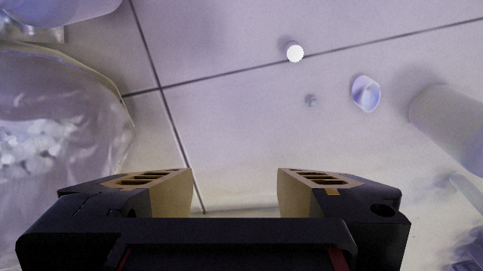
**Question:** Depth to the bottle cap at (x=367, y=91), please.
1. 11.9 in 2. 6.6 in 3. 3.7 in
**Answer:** 1. 11.9 in

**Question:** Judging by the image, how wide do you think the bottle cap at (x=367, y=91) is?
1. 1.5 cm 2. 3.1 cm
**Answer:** 2. 3.1 cm

